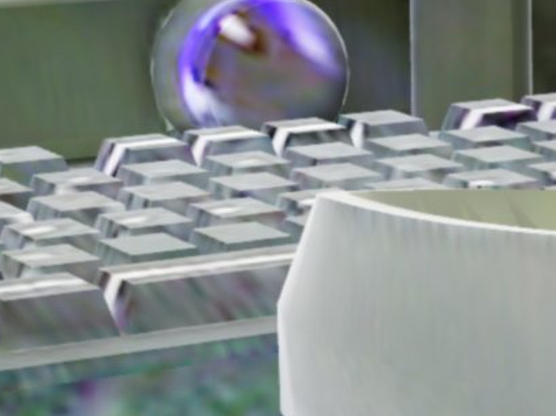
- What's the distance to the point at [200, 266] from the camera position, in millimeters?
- 533 mm
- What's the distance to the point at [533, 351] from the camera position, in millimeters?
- 365 mm
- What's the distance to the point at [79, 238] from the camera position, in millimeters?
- 558 mm
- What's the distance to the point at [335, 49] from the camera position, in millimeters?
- 796 mm
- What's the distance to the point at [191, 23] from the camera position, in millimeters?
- 794 mm
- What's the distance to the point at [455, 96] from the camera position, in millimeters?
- 803 mm
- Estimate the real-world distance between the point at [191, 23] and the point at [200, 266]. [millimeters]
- 267 mm
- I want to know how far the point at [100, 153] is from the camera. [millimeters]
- 645 mm
